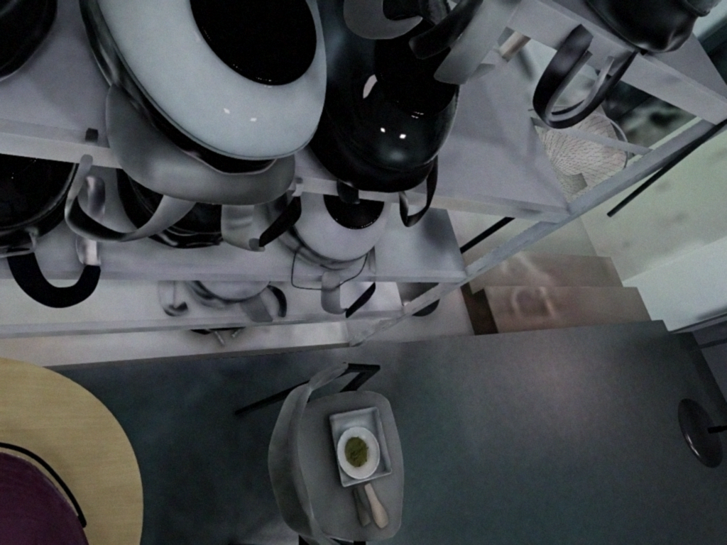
> How far apart, point to point, are the white rounded container at (236,82) and the chair at (335,514) (metres)? Leave out the unit.
1.20
> Camera-to-white plate at (361,471) range (metres)? Leave out the unit.
1.43
> Give the depth of the chair at (335,514) relative to the camera. [metres] Leave out the unit.
1.35
> What's the distance from my viewpoint to the white rounded container at (236,82) (metres)? Leave out the unit.
0.60
> between the spot at pixel (431,421) and the beige paddle at (378,512) which is further from camera
spot at pixel (431,421)
> the depth at the spot at pixel (411,99) (metres)? Leave out the unit.
0.82
> How much extra distance from the camera does the spot at pixel (448,242) have compared with the spot at pixel (80,321) (metres)? Leave out the unit.
0.36
